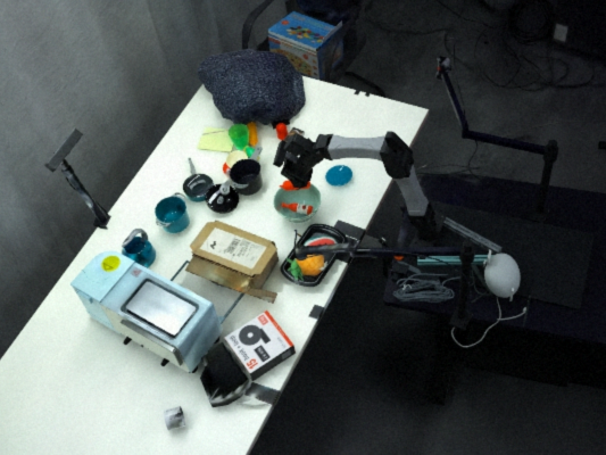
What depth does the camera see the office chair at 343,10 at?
about 13.3 feet
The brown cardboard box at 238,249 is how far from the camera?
about 9.3 feet
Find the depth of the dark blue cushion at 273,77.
about 10.7 feet
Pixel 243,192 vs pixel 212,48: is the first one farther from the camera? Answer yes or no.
no
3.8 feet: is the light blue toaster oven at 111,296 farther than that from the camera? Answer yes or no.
yes
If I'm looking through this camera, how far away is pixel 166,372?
about 8.9 feet
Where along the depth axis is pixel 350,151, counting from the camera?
about 8.7 feet
